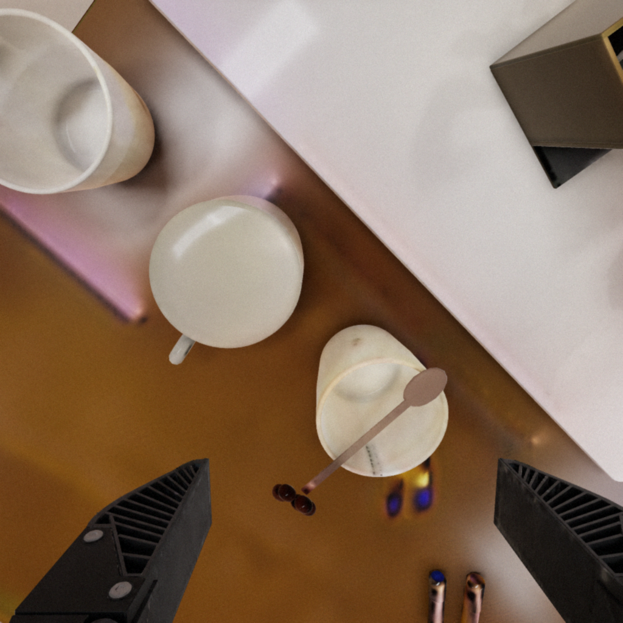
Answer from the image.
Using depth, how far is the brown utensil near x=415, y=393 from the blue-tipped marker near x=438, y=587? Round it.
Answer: approx 26 cm
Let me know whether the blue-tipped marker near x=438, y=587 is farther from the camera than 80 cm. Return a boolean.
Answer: False
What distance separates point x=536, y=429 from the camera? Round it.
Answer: Somewhere near 37 cm.
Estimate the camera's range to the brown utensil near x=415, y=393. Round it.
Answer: 25 cm or so.
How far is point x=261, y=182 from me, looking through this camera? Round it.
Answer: 30 cm from the camera.
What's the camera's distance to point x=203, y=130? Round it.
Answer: About 29 cm.
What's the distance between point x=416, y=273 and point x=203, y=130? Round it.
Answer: Straight line: 18 cm.
